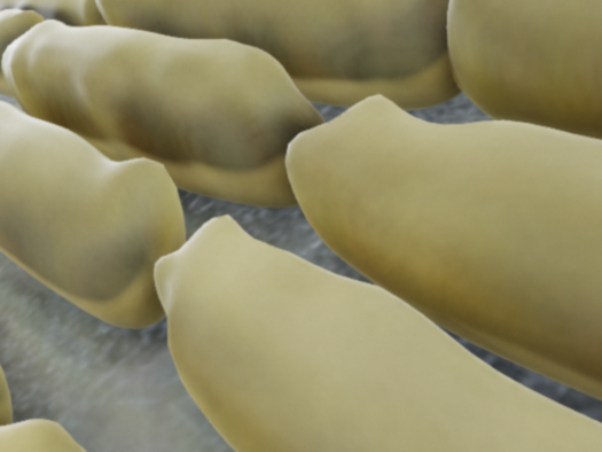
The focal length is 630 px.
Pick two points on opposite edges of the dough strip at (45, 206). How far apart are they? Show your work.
True size ≈ 3.5 cm
Endpoints: (21, 267), (74, 133)
Size in the image = √((74 - 21)² + (267 - 133)²) = 144 px
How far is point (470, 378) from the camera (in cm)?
7.6
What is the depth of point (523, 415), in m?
0.071
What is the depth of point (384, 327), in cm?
8.3
